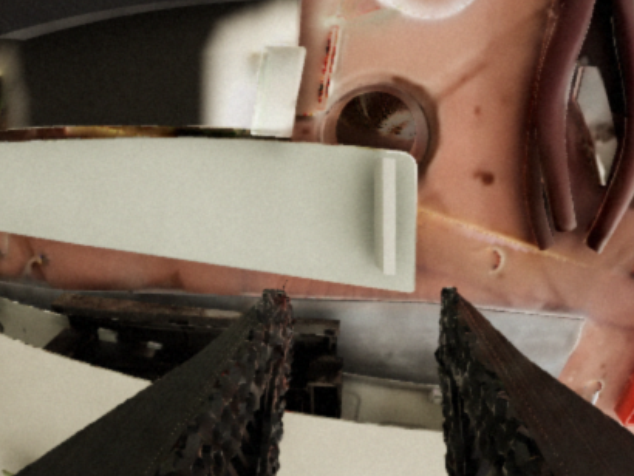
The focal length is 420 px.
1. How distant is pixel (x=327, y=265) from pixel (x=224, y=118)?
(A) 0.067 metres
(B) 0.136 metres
(A)
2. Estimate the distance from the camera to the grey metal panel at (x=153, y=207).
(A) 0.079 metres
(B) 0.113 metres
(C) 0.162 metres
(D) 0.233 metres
(C)
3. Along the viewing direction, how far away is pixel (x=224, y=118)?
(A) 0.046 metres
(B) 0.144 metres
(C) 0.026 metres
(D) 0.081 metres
(B)
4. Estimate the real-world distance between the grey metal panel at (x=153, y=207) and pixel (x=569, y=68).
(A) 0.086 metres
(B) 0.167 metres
(B)
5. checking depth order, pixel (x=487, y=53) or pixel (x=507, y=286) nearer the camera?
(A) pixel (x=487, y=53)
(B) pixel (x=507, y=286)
(A)
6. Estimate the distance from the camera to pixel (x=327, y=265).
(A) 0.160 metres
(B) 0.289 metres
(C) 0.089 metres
(A)
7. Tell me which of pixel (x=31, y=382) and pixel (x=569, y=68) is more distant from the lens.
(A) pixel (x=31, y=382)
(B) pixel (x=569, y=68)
(A)
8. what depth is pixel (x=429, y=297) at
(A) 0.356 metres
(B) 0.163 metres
(B)
